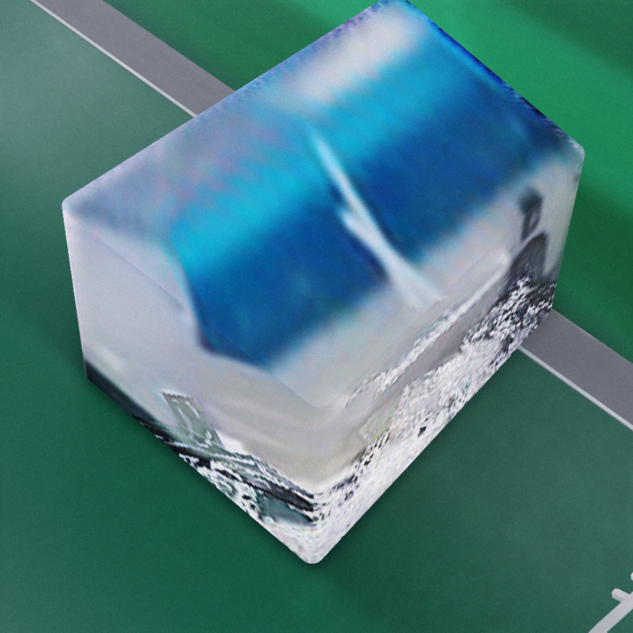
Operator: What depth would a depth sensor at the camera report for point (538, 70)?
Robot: Approximately 0.874 meters
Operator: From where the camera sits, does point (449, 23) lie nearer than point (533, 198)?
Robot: Nope
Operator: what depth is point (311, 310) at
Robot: Approximately 0.564 meters
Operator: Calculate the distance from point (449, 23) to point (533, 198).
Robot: Approximately 0.316 meters
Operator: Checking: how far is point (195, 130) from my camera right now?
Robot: Approximately 0.637 meters
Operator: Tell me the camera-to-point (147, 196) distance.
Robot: Approximately 0.604 meters
